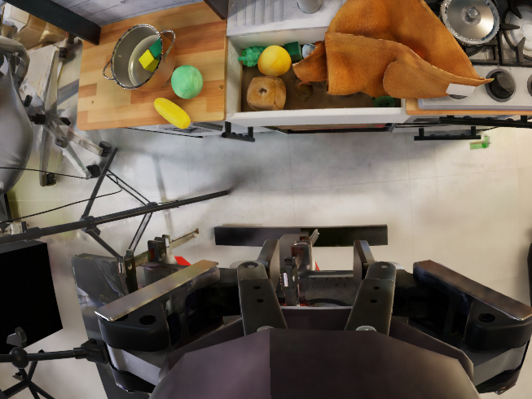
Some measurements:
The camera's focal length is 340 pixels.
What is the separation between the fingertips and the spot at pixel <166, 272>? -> 40.1 centimetres
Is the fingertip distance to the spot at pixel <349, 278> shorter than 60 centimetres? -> Yes
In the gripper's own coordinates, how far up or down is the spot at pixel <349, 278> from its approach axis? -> Down by 12.8 centimetres
